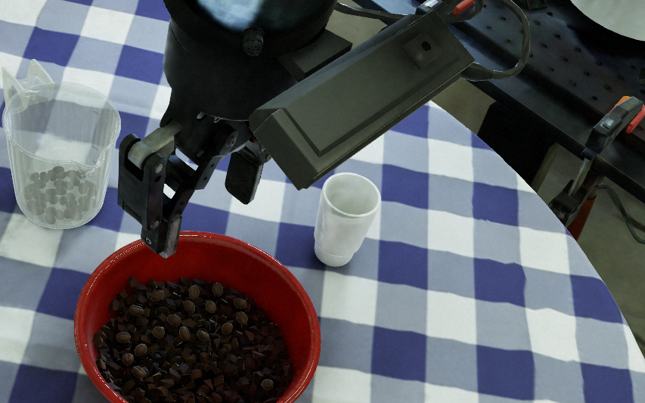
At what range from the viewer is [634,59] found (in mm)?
1056

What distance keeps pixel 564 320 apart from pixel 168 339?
319mm

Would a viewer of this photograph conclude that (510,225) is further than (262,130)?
Yes

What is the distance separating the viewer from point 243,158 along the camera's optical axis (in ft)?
2.17

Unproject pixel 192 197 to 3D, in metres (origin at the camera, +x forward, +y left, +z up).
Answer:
(0.842, 0.104, 0.003)

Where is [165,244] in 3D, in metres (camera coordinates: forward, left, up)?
(0.630, 0.094, -0.026)

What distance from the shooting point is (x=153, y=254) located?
73.6cm

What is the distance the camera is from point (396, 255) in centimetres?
84.5

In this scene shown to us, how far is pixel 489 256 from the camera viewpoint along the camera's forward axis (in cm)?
86.4

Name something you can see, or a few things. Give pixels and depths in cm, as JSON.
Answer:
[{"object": "white cup", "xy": [340, 240], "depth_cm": 79.1}, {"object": "red bowl", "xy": [193, 259], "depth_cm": 75.2}, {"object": "clear jug", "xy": [62, 138], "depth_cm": 81.3}]

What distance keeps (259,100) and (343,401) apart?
0.28 m

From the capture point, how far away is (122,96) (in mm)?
903

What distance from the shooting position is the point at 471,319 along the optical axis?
32.13 inches

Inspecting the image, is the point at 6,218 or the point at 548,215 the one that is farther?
the point at 548,215

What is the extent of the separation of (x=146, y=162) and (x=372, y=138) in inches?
4.90

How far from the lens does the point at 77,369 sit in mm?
717

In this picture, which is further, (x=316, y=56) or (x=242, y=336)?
(x=242, y=336)

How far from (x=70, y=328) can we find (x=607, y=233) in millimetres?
1444
